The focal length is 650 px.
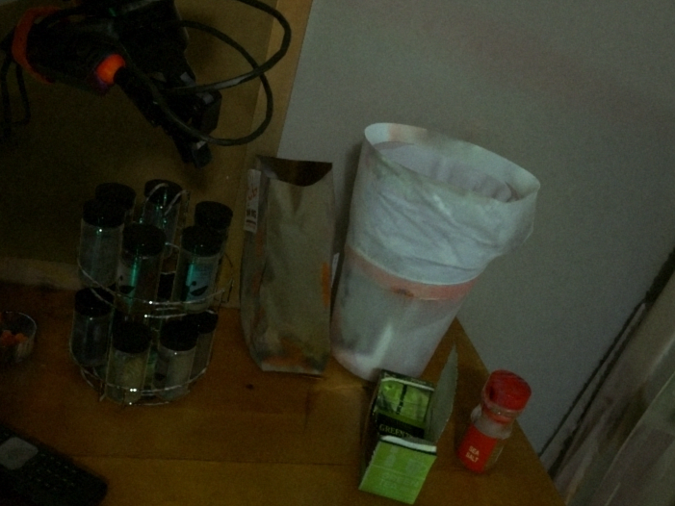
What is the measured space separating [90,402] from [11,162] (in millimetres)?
330

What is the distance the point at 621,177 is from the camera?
3.970 feet

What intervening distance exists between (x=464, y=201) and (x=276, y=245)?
0.785 ft

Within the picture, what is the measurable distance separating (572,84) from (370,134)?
41.8 cm

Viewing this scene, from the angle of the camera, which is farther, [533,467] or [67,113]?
[533,467]

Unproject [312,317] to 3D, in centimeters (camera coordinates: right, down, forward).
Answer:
(-3.4, 8.7, 87.3)

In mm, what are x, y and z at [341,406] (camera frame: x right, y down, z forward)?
(5, 208, 883)

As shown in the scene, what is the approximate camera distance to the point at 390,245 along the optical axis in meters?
0.827

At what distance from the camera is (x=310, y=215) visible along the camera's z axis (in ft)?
2.623

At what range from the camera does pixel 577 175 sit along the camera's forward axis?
1.188 metres

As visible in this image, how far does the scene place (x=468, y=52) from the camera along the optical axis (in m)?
1.027

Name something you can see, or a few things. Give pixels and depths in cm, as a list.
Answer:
- green tea box [386,431]: 79.3 cm
- spice jar [133,339]: 72.8 cm
- spice bottle [479,444]: 82.3 cm
- white lined bin [467,210]: 76.6 cm
- black remote control [60,486]: 63.1 cm
- paper bag [303,217]: 80.1 cm

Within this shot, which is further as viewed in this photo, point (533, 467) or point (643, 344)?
point (643, 344)

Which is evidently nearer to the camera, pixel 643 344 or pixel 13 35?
pixel 13 35

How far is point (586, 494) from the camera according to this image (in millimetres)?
1414

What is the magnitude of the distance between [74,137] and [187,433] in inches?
15.96

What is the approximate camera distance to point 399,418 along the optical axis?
0.806 metres

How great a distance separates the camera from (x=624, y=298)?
1374 millimetres
